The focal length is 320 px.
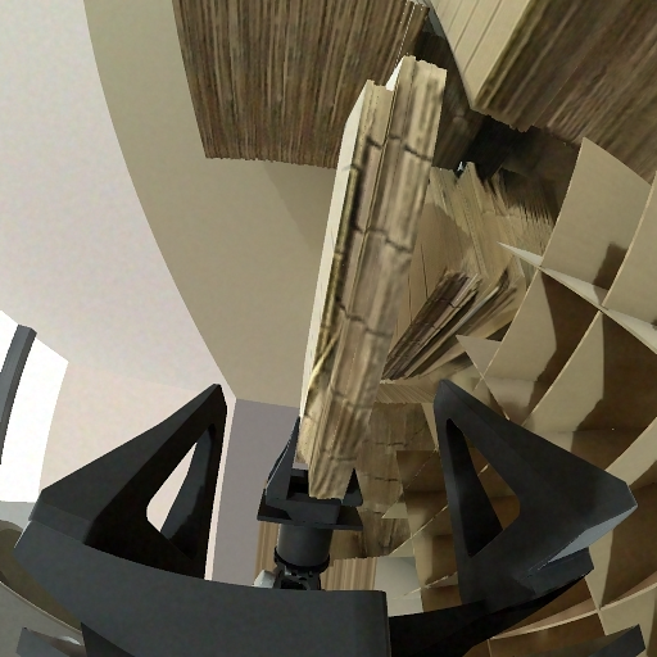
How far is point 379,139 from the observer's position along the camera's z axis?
0.553 feet

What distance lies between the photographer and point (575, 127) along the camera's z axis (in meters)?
0.191

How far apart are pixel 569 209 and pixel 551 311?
0.063 meters

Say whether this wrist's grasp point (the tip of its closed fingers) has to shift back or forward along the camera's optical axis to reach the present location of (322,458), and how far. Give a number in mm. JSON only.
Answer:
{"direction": "forward", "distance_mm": 114}

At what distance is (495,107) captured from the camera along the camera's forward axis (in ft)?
0.654

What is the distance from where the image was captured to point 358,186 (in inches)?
7.18

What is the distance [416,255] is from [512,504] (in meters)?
0.325

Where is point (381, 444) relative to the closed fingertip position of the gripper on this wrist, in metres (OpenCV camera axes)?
(0.105, 0.206, 0.489)

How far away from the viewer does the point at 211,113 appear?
1.404 ft

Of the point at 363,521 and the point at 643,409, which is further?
the point at 363,521

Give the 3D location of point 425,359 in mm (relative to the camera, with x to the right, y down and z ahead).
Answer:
(160, 52, 514)

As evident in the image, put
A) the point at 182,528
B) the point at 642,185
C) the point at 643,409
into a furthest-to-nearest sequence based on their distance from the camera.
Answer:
the point at 643,409
the point at 642,185
the point at 182,528

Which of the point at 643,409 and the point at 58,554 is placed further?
the point at 643,409

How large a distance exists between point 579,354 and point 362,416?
145mm

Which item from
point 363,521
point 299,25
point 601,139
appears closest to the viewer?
point 601,139

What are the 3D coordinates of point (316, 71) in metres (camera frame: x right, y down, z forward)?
(-0.017, -0.368, 0.357)

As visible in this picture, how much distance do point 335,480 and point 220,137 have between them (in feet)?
1.856

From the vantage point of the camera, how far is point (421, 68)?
13.3 cm

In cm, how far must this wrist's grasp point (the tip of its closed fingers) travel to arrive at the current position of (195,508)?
6.2

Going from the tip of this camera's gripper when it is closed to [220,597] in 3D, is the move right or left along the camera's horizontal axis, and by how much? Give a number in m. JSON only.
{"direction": "left", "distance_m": 0.016}

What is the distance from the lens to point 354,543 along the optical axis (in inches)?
22.60

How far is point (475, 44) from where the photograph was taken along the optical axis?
0.185 meters

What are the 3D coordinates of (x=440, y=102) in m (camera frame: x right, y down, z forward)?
(0.064, -0.128, 0.143)

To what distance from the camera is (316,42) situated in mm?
308

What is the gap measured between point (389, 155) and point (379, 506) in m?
0.639

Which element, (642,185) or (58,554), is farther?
(642,185)

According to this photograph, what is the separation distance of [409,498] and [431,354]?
0.262 meters
